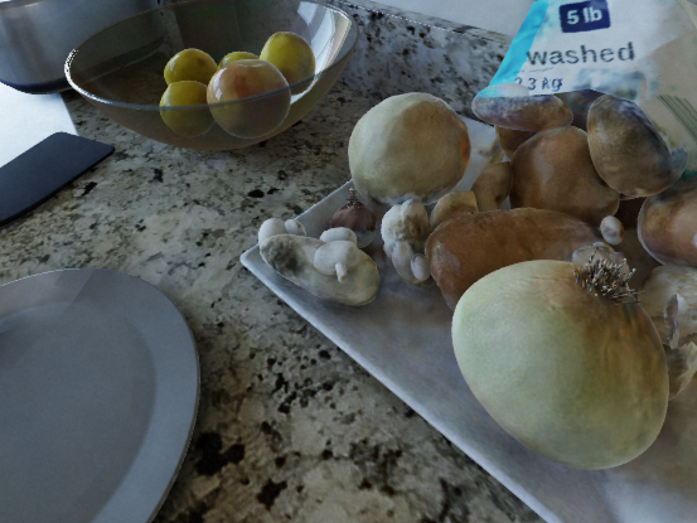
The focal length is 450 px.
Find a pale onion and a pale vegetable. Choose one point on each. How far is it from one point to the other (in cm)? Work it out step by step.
Pale onion: pixel (387, 173), depth ≈ 31.5 cm
Pale vegetable: pixel (315, 266), depth ≈ 28.7 cm
Difference in the image plane ≈ 8.0 cm
Depth difference = 31.5 - 28.7 = 2.8 cm
Total distance = sqrt(difference in the image plane^2 + depth difference^2) = sqrt(8.0^2 + 2.8^2) = 8.5 cm
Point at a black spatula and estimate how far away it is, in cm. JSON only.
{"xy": [40, 165], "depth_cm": 47.6}
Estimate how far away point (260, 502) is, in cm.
22.9
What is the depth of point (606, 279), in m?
0.18
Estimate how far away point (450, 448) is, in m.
0.24
